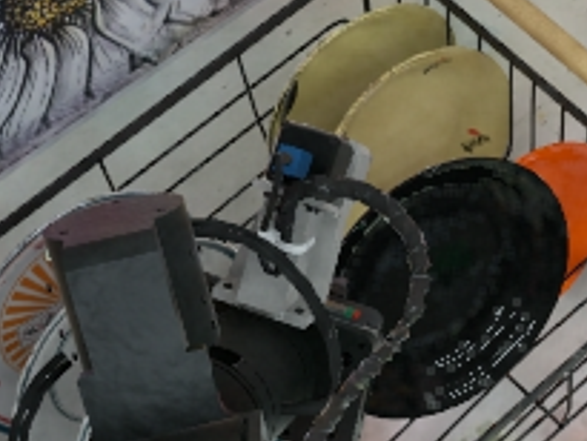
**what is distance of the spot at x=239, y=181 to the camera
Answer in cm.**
approx. 131 cm

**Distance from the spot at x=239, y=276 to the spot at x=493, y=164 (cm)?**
approx. 16 cm

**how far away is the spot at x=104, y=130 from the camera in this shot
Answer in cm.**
approx. 134 cm

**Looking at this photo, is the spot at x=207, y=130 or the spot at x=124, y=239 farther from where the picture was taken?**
the spot at x=207, y=130

